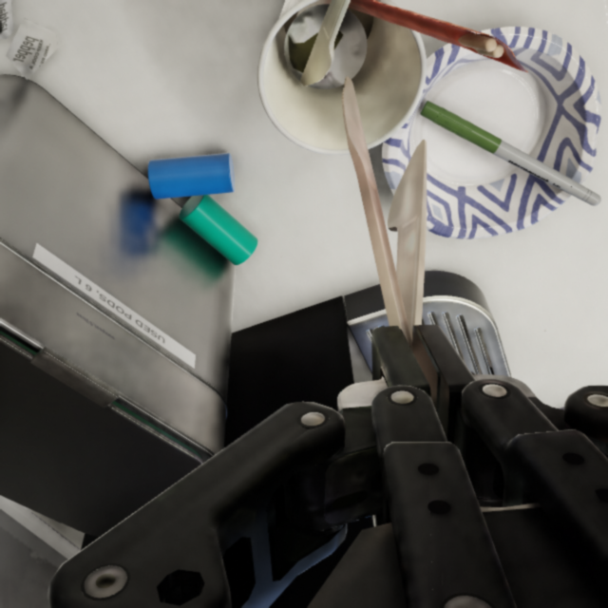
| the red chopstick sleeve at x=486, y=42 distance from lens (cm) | 22 |
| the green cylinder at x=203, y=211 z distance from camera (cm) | 49 |
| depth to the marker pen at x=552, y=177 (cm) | 46 |
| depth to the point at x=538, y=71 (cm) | 45 |
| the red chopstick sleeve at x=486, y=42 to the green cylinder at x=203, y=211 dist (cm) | 30 |
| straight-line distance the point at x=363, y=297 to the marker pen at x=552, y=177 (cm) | 18 |
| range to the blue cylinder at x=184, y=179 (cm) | 47 |
